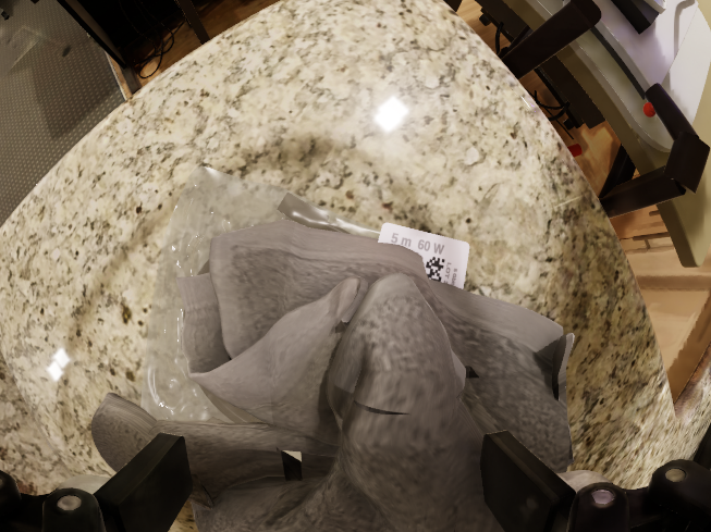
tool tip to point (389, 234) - 4.1 in
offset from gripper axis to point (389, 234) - 1.1 in right / 2.9 in up
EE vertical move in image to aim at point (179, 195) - up
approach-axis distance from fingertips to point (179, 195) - 3.6 in
